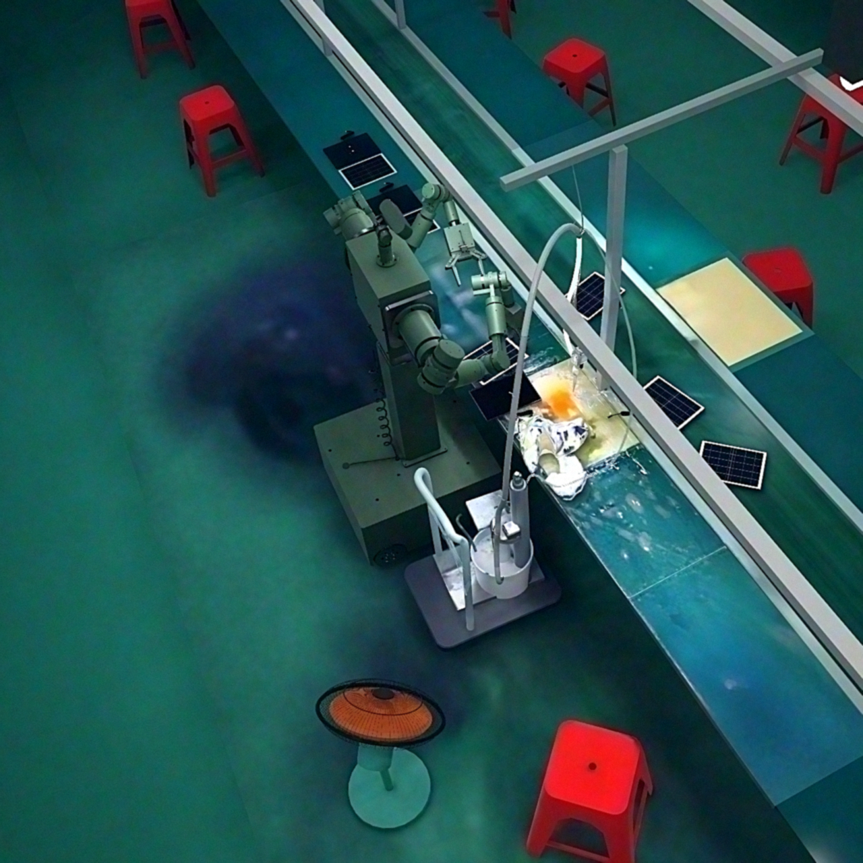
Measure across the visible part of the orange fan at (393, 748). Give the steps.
Physical span: about 49.8 cm
Edges: (366, 678), (419, 816)
Span in pixels = sqrt((419 - 366)^2 + (816 - 678)^2) = 148 px
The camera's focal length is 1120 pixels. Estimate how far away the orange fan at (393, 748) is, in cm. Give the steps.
Distance from the camera = focal length * physical span / span in pixels = 1120 * 49.8 / 148 = 376.9 cm
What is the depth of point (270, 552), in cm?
444.5
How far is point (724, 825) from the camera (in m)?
3.627
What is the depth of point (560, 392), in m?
3.875
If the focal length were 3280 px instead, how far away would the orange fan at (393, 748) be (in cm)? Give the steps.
Distance from the camera = focal length * physical span / span in pixels = 3280 * 49.8 / 148 = 1103.7 cm
